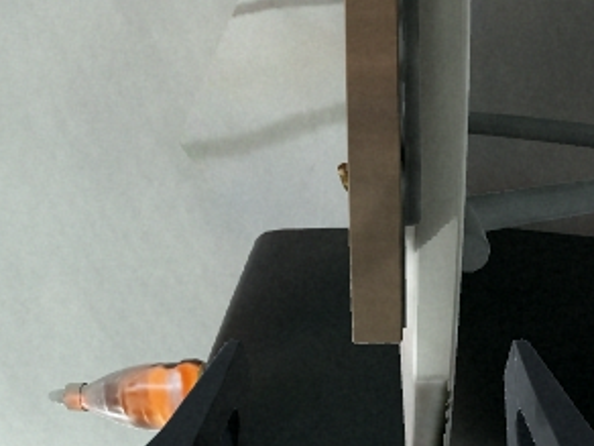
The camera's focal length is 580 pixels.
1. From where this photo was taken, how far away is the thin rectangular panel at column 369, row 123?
Estimated at 5.0 inches.
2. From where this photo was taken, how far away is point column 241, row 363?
Estimated at 5.0 inches.
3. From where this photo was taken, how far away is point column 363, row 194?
Estimated at 5.1 inches.
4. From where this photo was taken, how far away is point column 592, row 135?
Estimated at 16.2 inches.
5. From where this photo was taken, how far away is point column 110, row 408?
Estimated at 15.6 inches.
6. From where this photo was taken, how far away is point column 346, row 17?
Estimated at 4.9 inches.
